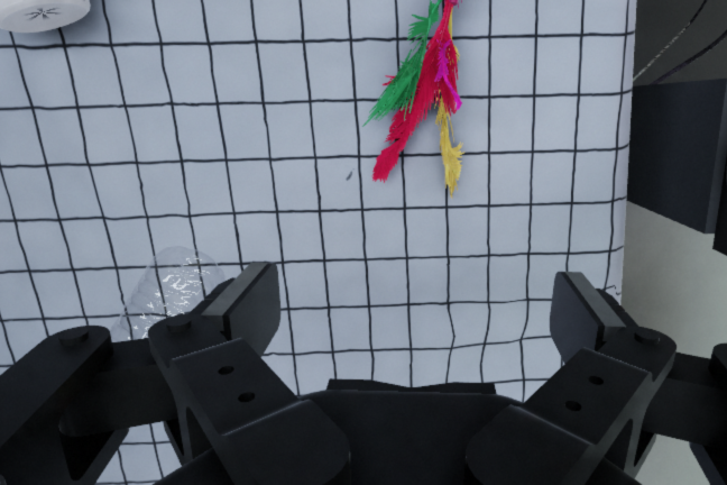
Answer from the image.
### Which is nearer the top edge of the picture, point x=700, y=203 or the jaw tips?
point x=700, y=203

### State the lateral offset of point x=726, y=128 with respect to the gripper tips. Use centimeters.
right: 27.2

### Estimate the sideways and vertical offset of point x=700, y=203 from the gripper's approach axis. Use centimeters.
right: 26.7; down: 4.7

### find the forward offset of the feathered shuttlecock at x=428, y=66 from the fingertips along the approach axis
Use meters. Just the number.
0.256

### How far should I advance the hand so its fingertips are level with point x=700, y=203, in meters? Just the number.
0.302

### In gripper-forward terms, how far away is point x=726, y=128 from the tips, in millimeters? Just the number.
293

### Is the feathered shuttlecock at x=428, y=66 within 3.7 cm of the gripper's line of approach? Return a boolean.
false

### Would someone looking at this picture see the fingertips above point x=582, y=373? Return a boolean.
true

